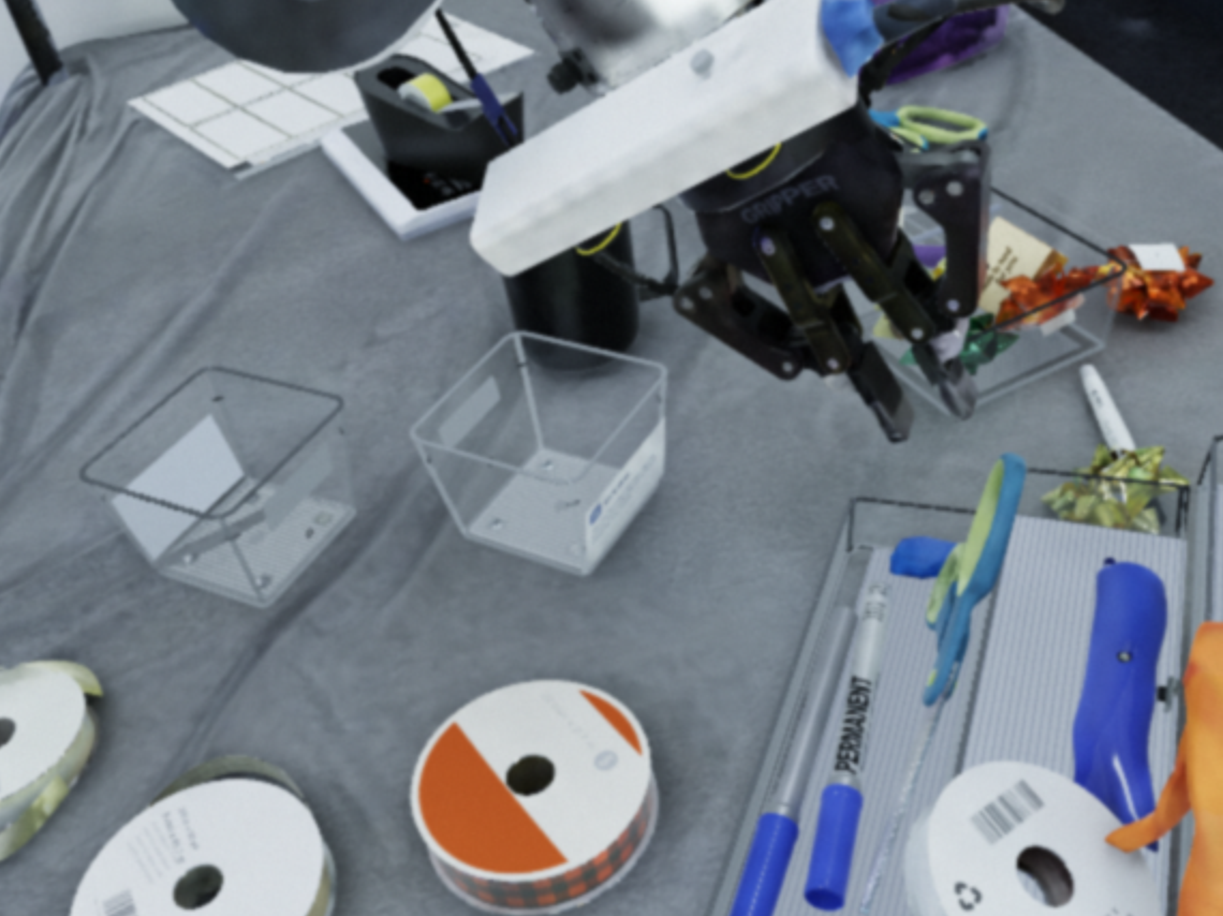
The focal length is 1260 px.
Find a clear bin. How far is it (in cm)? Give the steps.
Pixel: (211, 511)
Opposite edges: (148, 559), (341, 399)
Size in the image = √((341 - 148)² + (559 - 399)²) = 251 px
Physical size ≈ 13.1 cm
Distance from the camera = focal length × physical size / size in the image = 1260 × 13.1 / 251 = 65.8 cm
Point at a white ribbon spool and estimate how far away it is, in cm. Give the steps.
Pixel: (992, 805)
Opposite edges: (905, 851), (1162, 915)
Size in the image = √((1162 - 905)² + (915 - 851)²) = 265 px
Physical size ≈ 8.5 cm
Distance from the camera = focal length × physical size / size in the image = 1260 × 8.5 / 265 = 40.4 cm
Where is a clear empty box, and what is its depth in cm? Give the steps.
Pixel: (558, 466)
Opposite edges: (426, 411), (658, 481)
Size in the image = √((658 - 426)² + (481 - 411)²) = 242 px
Physical size ≈ 12.7 cm
Distance from the camera = focal length × physical size / size in the image = 1260 × 12.7 / 242 = 66.1 cm
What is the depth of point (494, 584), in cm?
64.9
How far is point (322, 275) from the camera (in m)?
0.91
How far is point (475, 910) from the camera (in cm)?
50.7
